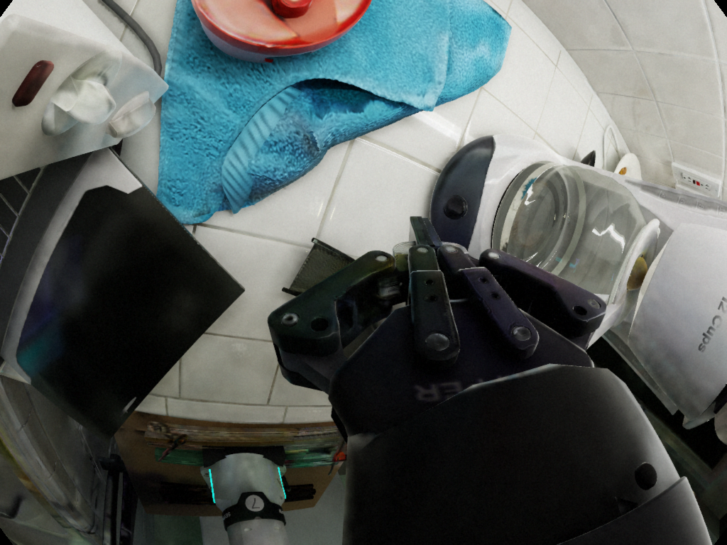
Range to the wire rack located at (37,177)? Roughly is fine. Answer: 4 in
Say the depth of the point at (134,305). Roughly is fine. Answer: 8 in
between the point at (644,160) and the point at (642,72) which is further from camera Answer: the point at (644,160)
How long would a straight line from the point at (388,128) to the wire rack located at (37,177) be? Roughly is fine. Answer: 11 in
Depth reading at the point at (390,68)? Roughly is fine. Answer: 8 in
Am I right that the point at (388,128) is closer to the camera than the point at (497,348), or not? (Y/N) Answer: N
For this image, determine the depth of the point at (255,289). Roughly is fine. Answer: 11 in
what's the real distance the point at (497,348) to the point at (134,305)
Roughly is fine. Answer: 10 in
